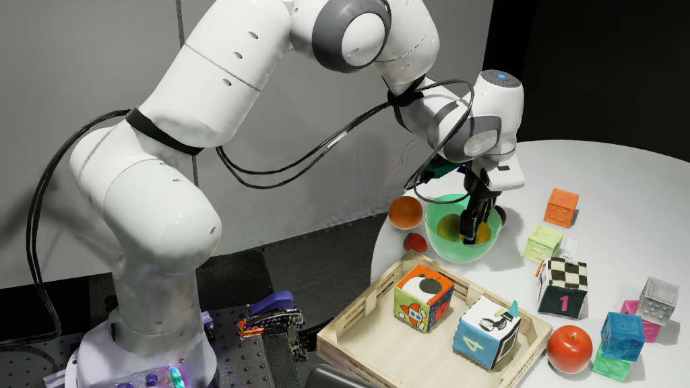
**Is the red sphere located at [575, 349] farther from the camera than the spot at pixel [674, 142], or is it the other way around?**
The spot at pixel [674, 142].

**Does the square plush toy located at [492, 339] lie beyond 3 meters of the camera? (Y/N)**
N.

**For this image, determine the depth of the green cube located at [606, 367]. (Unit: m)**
1.34 meters.

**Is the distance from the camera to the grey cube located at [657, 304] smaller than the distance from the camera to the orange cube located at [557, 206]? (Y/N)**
Y.

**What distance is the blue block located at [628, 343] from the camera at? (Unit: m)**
1.29 meters.

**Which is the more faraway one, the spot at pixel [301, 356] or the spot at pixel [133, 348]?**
The spot at pixel [301, 356].

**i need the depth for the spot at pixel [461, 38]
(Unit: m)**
2.45 meters.

